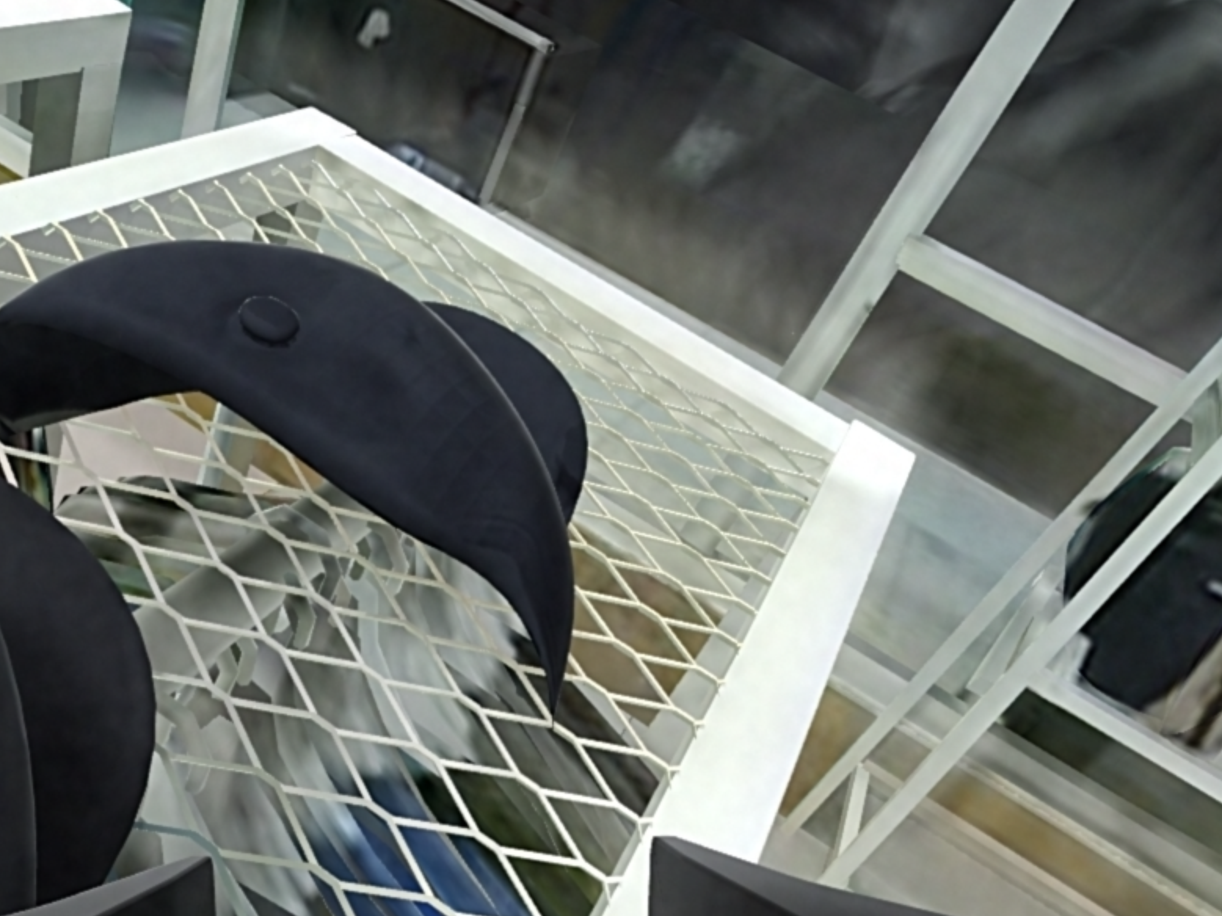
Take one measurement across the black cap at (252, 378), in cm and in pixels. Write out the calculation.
Physical size ≈ 16.3 cm
Opposite edges: (55, 271), (570, 551)
Size in pixels = √((570 − 55)² + (551 − 271)²) = 586 px
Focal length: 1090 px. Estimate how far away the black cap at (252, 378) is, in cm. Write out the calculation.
Depth = focal length × physical size / size in pixels = 1090 × 16.3 / 586 = 30.3 cm
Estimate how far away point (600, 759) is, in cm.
64.9
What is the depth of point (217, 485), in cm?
75.3
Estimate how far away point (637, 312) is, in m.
0.585
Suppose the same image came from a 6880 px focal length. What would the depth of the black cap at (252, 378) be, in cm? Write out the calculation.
Depth = focal length × physical size / size in pixels = 6880 × 16.3 / 586 = 191.4 cm
